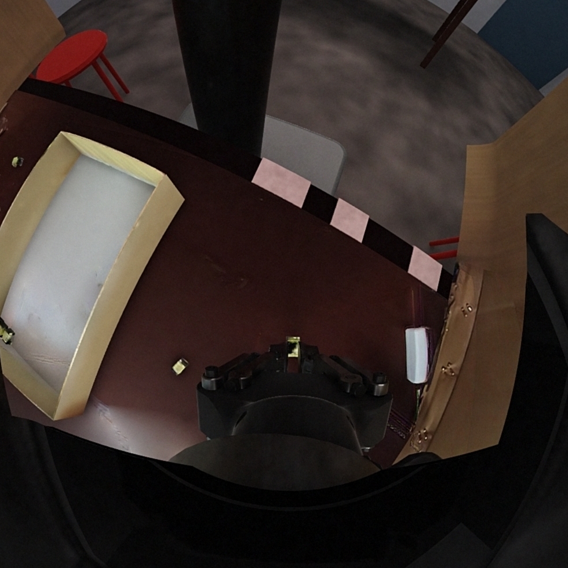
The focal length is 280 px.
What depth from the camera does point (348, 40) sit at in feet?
3.925

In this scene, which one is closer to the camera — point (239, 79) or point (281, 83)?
point (239, 79)

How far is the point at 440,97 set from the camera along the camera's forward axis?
4.056 feet

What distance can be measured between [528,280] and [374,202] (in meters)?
1.185

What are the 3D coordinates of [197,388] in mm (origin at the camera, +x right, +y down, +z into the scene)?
(-39, 48, 117)

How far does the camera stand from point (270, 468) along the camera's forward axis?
39mm

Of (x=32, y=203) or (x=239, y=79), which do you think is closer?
(x=32, y=203)

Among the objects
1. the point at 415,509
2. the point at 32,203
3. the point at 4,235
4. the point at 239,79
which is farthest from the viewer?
the point at 239,79

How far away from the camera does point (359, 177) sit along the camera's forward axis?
1.093 m

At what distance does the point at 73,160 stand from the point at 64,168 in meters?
0.015

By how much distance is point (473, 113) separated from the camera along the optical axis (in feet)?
4.157

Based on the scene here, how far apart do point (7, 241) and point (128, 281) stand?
16.8cm

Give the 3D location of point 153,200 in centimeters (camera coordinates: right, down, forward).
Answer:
(-10.9, -7.0, 21.0)

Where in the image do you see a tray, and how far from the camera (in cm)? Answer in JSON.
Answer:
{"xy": [57, 251], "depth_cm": 23.3}

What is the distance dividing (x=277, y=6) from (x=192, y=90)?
0.179m

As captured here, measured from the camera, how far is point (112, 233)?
0.244 metres

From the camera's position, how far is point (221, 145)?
10.88 inches

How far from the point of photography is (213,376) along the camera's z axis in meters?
0.119
